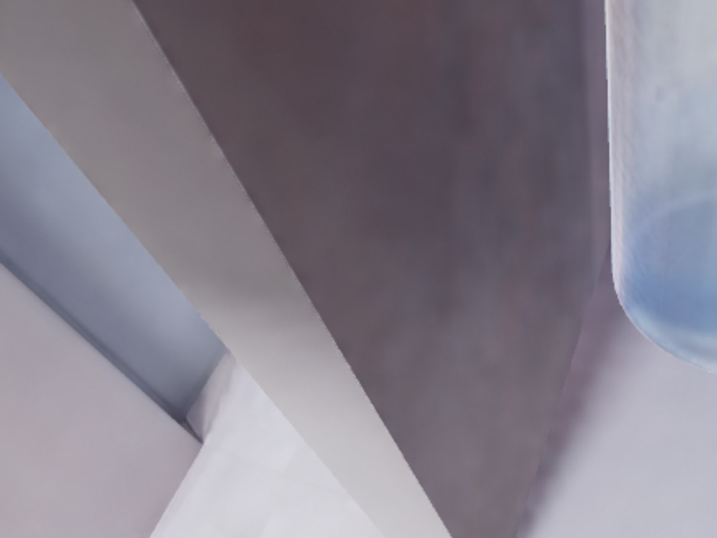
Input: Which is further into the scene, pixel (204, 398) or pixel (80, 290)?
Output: It's pixel (204, 398).
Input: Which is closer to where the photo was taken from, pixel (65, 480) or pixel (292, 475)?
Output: Pixel (65, 480) is nearer the lens.
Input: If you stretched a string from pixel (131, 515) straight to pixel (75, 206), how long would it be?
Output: That's roughly 54.3 cm.
